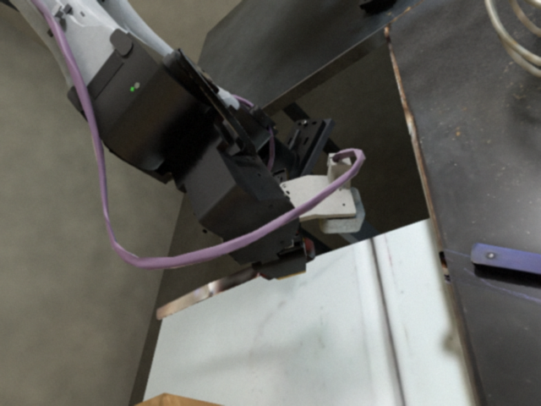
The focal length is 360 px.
**Question:** I'd like the distance from the camera to the large wire whisk at column 511, row 44. Use centimetres. Reply in plain English.
**Answer:** Close to 30.4 centimeters.

**Question:** I'd like the distance from the camera to the spot at column 294, row 310. Use centimetres. Reply in plain English.
**Answer:** Close to 59.1 centimeters.

**Question:** I'd like the distance from the camera to the blue handled knife at column 522, row 263. Use centimetres. Reply in plain English.
**Answer:** Close to 30.3 centimeters.

**Question:** I'd like the distance from the camera to the spot at column 407, row 59. Use centimetres. Reply in plain English.
**Answer:** Close to 55.4 centimeters.

**Question:** I'd like the distance from the camera to the spot at column 498, row 45. Use centimetres. Reply in plain English.
**Answer:** Close to 45.0 centimeters.

**Question:** I'd like the distance from the camera to the spot at column 331, row 375. Use centimetres. Reply in plain English.
**Answer:** Close to 49.2 centimeters.

